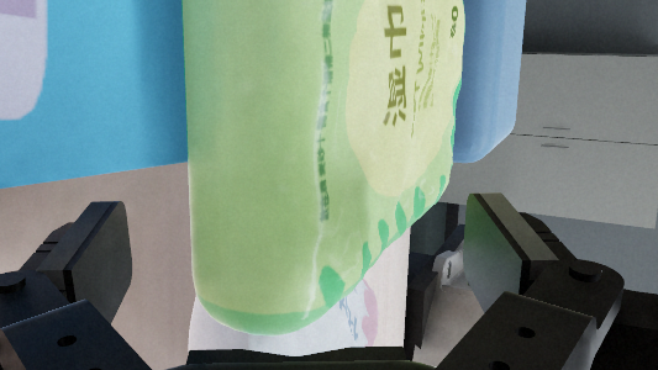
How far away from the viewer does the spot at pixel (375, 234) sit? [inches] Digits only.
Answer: 6.6
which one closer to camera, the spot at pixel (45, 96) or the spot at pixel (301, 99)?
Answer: spot at pixel (45, 96)
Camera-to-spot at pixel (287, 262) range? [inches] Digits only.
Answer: 5.2
